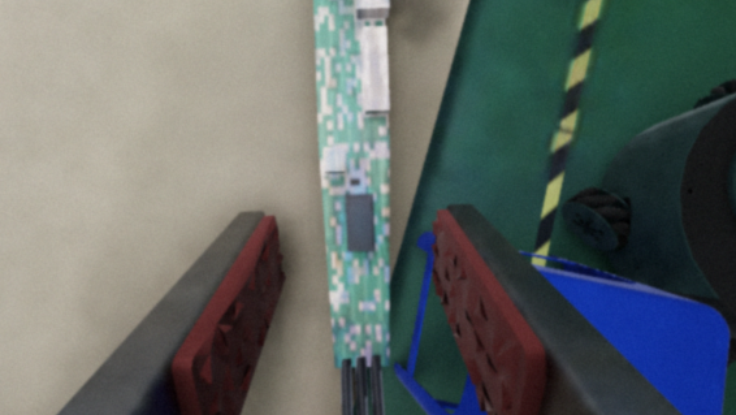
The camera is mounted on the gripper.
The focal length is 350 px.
the green circuit board at (366,229) distance from lens: 7 centimeters
farther from lens, the surface at (427,219) or the surface at (55,187): the surface at (427,219)
nearer the camera, the surface at (167,342) or the surface at (159,51): the surface at (167,342)
the surface at (675,150) camera distance: 67 centimeters
viewer distance to the surface at (22,77): 8 centimeters
the surface at (154,18) distance to camera: 8 centimeters
